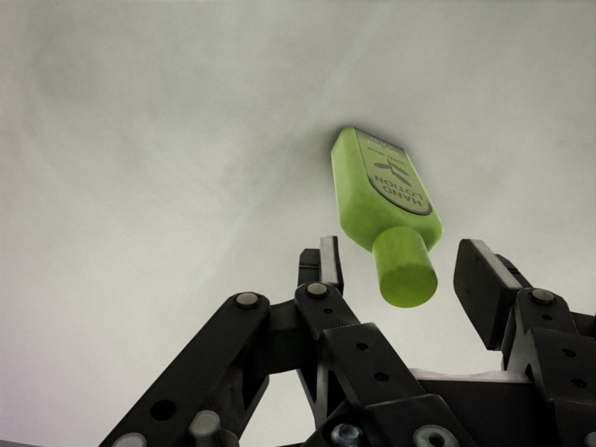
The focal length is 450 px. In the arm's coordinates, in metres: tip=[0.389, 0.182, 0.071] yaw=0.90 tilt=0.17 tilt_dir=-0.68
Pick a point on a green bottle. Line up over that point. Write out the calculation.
Green bottle: pixel (382, 199)
Spot straight below the gripper: (392, 248)
Offset right in the picture ~ -0.003 m
Offset up in the picture ~ 0.014 m
Picture right, in the arm's axes = (cos(yaw), sin(yaw)) = (cos(0.90), sin(0.90)) = (0.622, 0.783)
Picture up, in the arm's axes = (-sin(yaw), cos(yaw)) = (-0.783, 0.622)
Move = offset right * picture right + offset up * picture up = -0.003 * (0.622, 0.783) + 0.014 * (-0.783, 0.622) = (-0.013, 0.006) m
Target = tip + move = (0.389, 0.182) + (-0.013, 0.006) = (0.376, 0.188) m
Distance to move = sqrt((-0.013)**2 + 0.006**2) = 0.014 m
Lined up before the move (within 0.02 m)? 0.014 < 0.02, so yes
